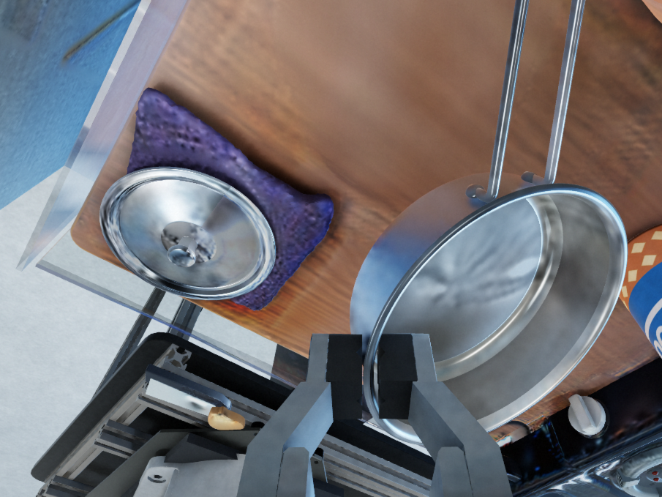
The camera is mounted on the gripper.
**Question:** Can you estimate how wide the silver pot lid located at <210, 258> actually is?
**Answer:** around 98 millimetres

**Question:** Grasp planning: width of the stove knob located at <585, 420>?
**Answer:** around 28 millimetres

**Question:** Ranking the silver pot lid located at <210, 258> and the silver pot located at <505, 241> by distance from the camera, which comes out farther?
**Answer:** the silver pot lid

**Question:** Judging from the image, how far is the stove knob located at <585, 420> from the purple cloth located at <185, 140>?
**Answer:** around 345 millimetres

